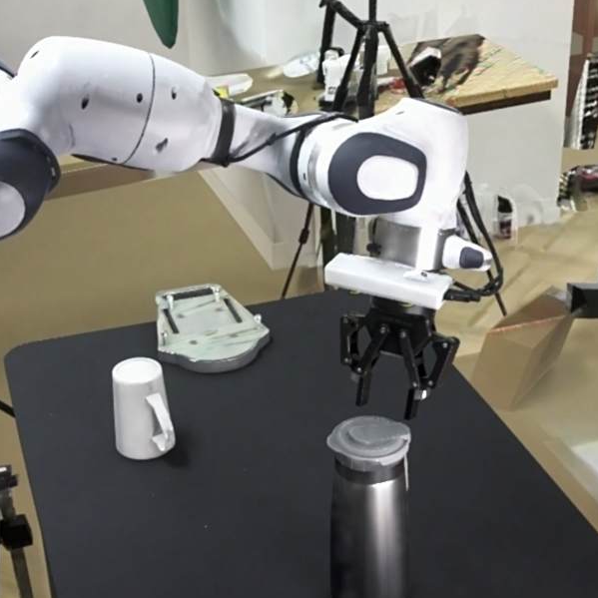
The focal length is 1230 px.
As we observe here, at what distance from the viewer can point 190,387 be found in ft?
6.35

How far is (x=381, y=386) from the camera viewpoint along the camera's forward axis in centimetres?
192.1

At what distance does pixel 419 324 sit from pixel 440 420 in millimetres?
479

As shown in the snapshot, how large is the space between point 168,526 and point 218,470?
14.0 centimetres

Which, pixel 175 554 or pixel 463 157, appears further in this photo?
pixel 175 554

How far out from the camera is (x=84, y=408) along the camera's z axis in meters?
1.89

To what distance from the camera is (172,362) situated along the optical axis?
200.0cm

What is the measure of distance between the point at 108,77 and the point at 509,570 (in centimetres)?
79.3

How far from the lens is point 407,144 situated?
1.30 metres

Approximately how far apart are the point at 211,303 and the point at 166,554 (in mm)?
659

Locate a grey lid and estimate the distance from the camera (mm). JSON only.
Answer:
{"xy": [360, 432], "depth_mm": 1374}

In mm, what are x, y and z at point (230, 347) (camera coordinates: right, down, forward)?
(-112, 80, 2001)

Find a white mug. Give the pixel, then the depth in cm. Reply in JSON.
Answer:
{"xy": [148, 425], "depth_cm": 173.7}

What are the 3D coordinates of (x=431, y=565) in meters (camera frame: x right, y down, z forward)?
(0.167, 0.334, 1.534)

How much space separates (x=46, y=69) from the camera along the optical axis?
3.695ft

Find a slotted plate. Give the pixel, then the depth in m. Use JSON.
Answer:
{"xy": [195, 327], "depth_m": 2.066}

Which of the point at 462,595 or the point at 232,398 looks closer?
the point at 462,595

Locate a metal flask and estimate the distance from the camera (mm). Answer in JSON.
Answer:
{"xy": [357, 505], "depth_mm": 1374}

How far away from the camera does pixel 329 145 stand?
129.4 centimetres

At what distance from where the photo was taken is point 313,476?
171.1cm
